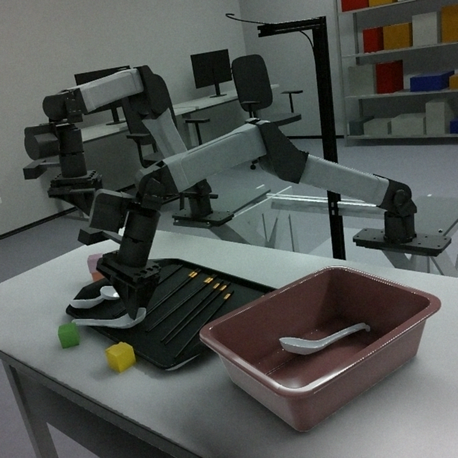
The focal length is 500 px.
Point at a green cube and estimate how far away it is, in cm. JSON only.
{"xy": [71, 334], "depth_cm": 92.8}
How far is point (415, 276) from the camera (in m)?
0.982
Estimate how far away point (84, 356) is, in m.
0.899
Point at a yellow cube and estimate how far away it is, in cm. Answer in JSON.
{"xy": [119, 356], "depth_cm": 82.4}
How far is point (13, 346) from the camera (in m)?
0.975
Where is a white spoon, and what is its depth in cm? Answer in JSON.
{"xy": [129, 322], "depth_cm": 97.2}
